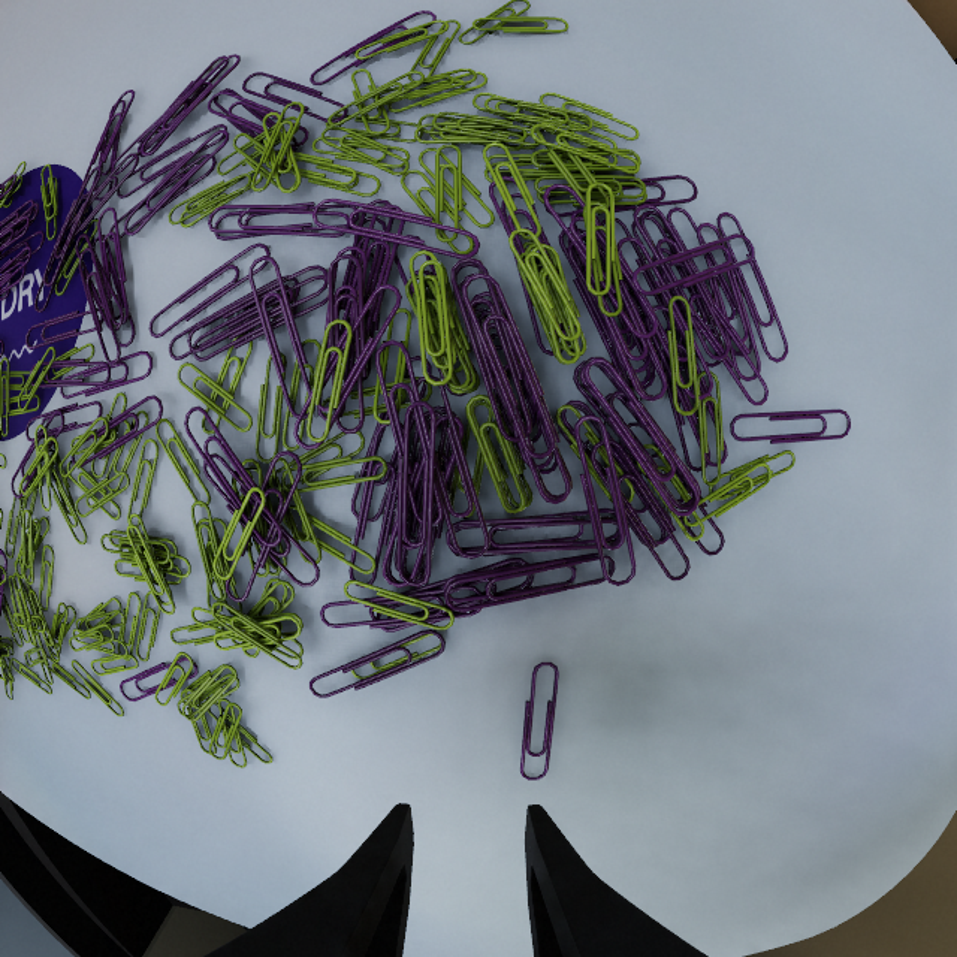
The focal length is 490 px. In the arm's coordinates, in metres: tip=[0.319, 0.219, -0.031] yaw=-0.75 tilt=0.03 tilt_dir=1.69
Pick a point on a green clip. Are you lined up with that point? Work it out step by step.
Green clip: pixel (260, 428)
Going straight down, the gripper lands at: (474, 710)
Error right in the picture: about -0.061 m
Error up in the picture: about 0.089 m
Picture right, in the arm's axes = (cos(yaw), sin(yaw)) = (cos(-0.75), sin(-0.75)) = (0.732, -0.682)
Picture up, in the arm's axes = (-sin(yaw), cos(yaw)) = (0.682, 0.732)
Move = error right * picture right + error up * picture up = -0.061 * (0.732, -0.682) + 0.089 * (0.682, 0.732) = (0.016, 0.107) m
New position = tip + move = (0.319, 0.219) + (0.016, 0.107) = (0.335, 0.326) m
Distance to move = sqrt(0.016^2 + 0.107^2) = 0.108 m
Lined up (within 0.02 m)? 0.108 >= 0.02, so no
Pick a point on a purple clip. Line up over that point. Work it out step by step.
Purple clip: pixel (525, 743)
Going straight down, the gripper lands at: (474, 710)
Error right in the picture: about 0.017 m
Error up in the picture: about -0.013 m
Picture right, in the arm's axes = (cos(yaw), sin(yaw)) = (cos(-0.75), sin(-0.75)) = (0.732, -0.682)
Picture up, in the arm's axes = (-sin(yaw), cos(yaw)) = (0.682, 0.732)
Move = error right * picture right + error up * picture up = 0.017 * (0.732, -0.682) + (-0.013) * (0.682, 0.732) = (0.004, -0.021) m
New position = tip + move = (0.319, 0.219) + (0.004, -0.021) = (0.323, 0.198) m
Distance to move = sqrt(0.004^2 + (-0.021)^2) = 0.021 m
Lined up before moving (within 0.02 m)? 0.021 >= 0.02, so no
